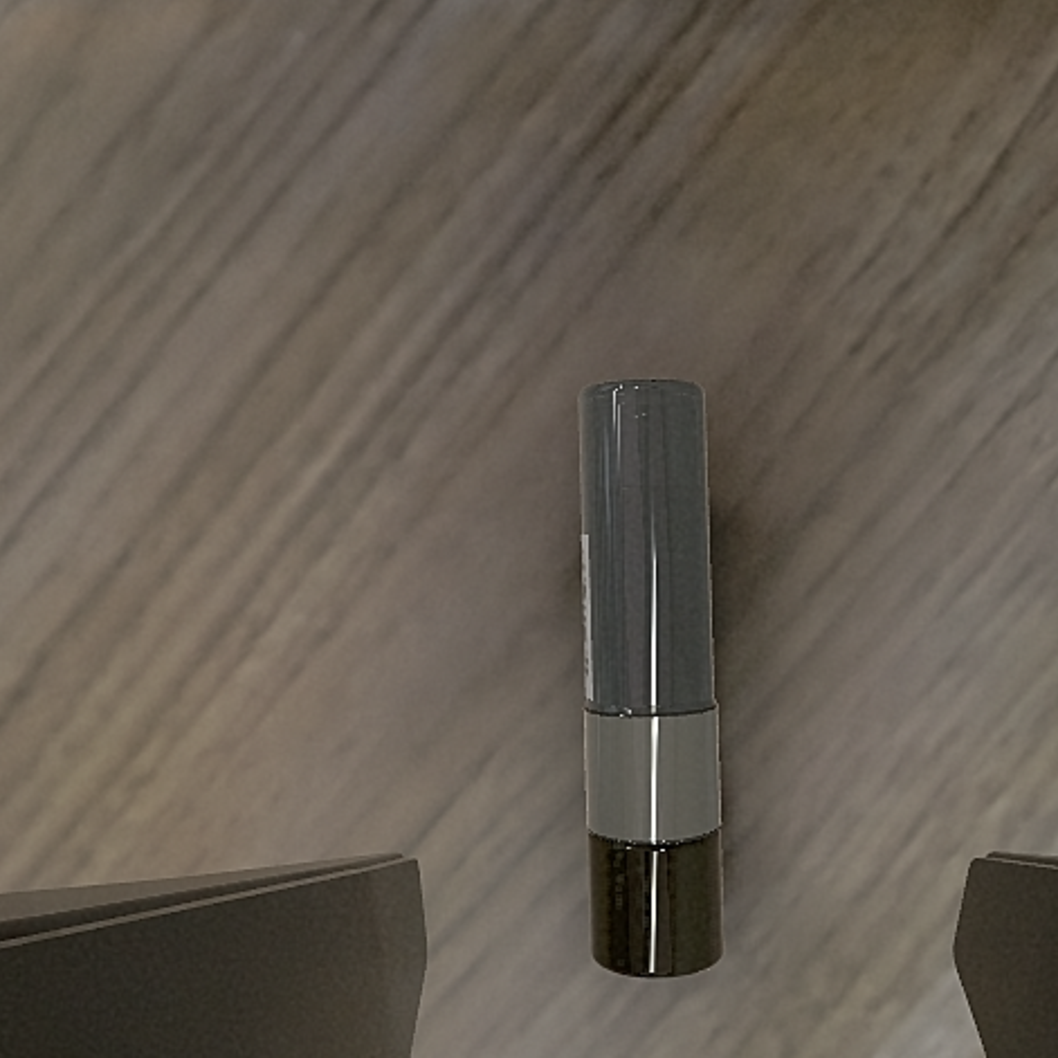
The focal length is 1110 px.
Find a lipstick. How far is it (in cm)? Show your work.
Location: (677, 922)
Edge pixels: (654, 844), (658, 979)
Apparent span = sqrt((658 - 654)^2 + (979 - 844)^2) = 135 px
Real span: about 1.7 cm
Distance from the camera = focal length * real span / apparent span = 1110 * 1.7 / 135 = 14.0 cm
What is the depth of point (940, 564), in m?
0.158
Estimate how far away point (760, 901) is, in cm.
15.7
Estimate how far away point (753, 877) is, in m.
0.157
